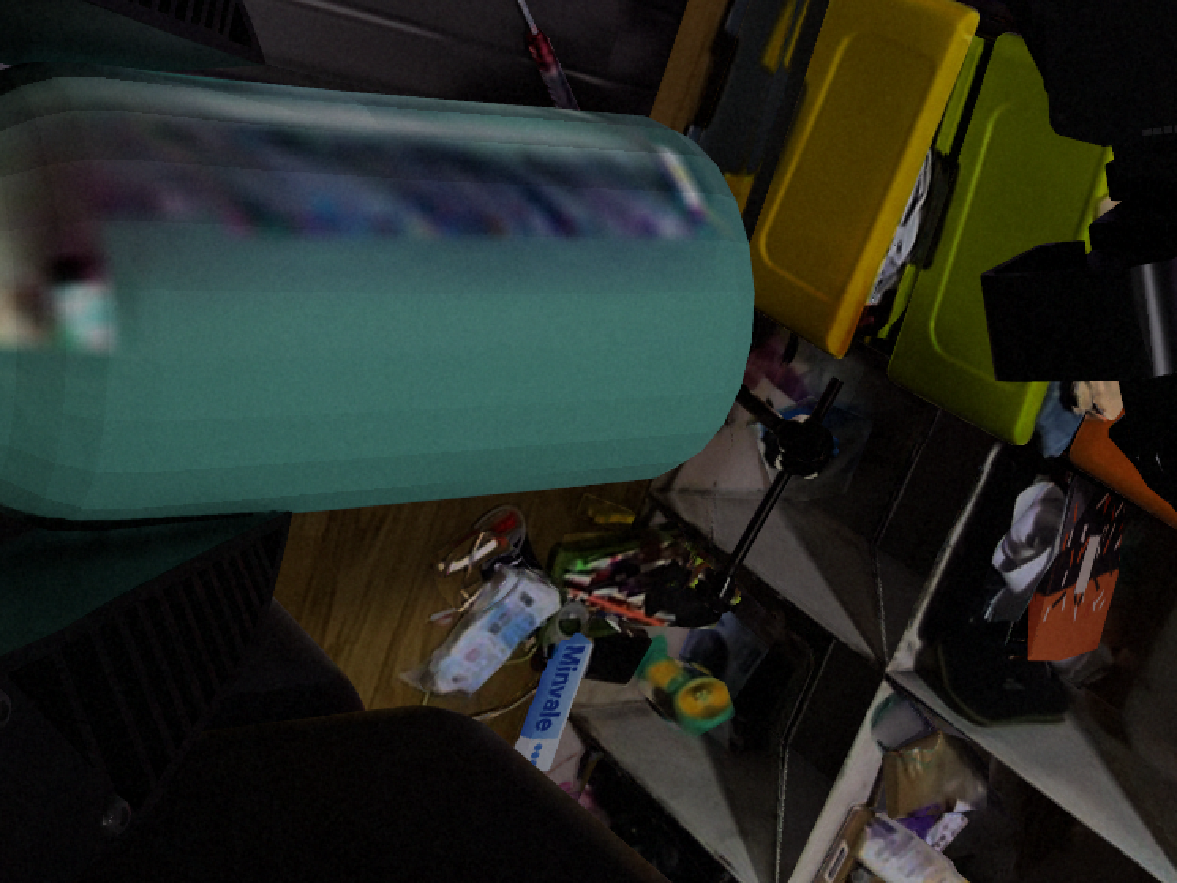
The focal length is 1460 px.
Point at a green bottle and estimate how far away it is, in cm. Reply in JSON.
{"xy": [124, 247], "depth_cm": 14.5}
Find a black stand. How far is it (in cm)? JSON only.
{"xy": [816, 444], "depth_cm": 149.2}
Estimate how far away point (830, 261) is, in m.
1.288
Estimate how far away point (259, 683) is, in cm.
40.5
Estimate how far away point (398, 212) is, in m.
0.165
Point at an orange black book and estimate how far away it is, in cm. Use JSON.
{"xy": [1057, 631], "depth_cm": 147.2}
